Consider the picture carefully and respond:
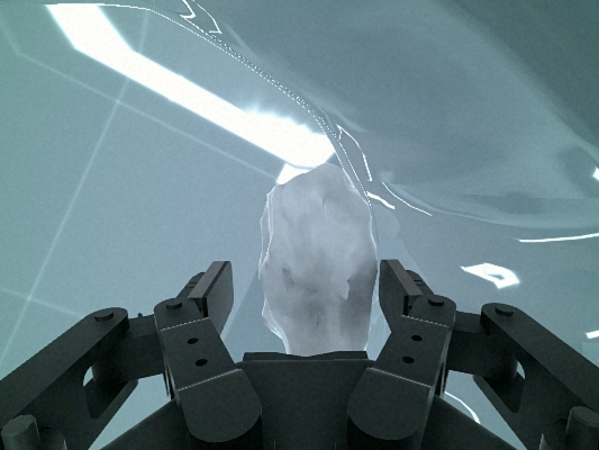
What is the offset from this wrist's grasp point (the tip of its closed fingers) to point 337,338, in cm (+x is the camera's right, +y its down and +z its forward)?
(1.2, 1.9, -2.1)

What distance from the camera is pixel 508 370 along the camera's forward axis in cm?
9.9

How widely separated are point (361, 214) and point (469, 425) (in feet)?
0.26

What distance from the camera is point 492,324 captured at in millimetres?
96

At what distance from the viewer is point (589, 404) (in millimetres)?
66

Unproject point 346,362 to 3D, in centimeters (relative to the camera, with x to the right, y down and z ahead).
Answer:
(1.1, 3.3, 8.2)

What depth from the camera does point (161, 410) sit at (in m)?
0.07

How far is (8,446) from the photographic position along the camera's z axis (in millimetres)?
65

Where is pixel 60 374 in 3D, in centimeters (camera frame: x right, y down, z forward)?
(-5.4, 3.4, 7.9)

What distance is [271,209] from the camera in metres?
0.14

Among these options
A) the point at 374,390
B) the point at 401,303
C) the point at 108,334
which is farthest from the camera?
the point at 401,303

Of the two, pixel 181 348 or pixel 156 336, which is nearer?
pixel 181 348

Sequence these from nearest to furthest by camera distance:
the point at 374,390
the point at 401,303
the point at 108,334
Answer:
the point at 374,390
the point at 108,334
the point at 401,303

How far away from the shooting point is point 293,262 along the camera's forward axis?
128mm

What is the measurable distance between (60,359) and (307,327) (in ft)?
0.25

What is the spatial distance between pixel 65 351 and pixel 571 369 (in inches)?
4.71

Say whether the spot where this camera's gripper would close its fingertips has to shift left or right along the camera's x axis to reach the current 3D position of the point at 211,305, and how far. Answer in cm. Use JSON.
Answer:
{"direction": "left", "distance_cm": 3.4}

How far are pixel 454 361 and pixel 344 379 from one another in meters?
0.05

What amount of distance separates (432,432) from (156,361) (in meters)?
0.08

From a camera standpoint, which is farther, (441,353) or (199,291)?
(199,291)

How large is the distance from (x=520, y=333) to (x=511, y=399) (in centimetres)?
2.0

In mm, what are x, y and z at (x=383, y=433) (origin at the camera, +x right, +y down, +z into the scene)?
(13, 32, 52)

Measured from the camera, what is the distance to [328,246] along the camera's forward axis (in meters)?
0.13

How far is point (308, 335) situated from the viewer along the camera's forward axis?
13.2 centimetres

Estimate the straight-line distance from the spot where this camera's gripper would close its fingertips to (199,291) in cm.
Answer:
5.0

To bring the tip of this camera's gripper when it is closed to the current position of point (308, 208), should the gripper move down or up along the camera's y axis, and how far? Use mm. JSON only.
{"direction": "up", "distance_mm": 31}
